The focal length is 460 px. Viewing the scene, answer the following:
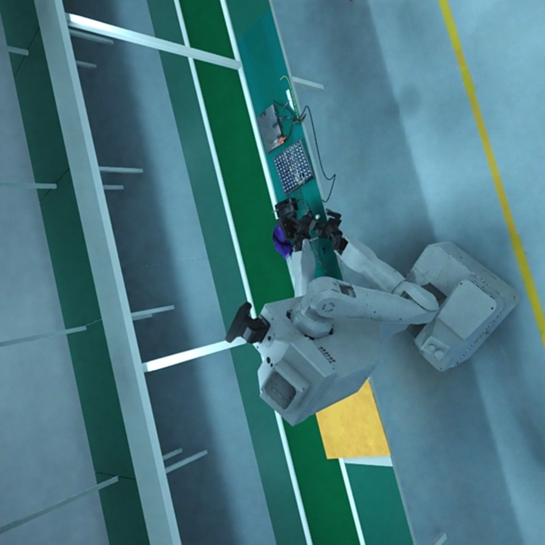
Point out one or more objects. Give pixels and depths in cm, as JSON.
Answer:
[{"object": "clear plastic tray", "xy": [310, 171], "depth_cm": 233.3}, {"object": "dark flat slab", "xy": [267, 132], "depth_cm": 251.5}]

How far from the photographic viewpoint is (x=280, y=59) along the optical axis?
2410mm

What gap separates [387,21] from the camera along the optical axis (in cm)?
275.3

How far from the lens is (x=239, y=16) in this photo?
101.97 inches

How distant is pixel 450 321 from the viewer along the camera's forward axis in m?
2.20

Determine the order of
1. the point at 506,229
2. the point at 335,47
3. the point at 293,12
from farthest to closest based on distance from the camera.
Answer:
the point at 293,12, the point at 335,47, the point at 506,229

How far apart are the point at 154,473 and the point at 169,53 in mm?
2656

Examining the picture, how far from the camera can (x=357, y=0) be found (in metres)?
2.88

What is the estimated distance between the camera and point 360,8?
287.0cm

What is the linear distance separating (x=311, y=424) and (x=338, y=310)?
1179 millimetres

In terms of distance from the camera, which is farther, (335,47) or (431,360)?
(335,47)

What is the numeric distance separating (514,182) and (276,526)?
7.943 ft

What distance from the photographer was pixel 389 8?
2.74 metres

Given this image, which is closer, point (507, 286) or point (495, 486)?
point (507, 286)

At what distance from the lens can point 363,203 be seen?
3.01 meters

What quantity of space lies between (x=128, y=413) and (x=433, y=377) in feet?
6.16

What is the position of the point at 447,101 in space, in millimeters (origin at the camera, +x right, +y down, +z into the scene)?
(972, -949, 2555)

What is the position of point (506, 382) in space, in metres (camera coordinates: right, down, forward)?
(1.270, 0.599, 2.496)
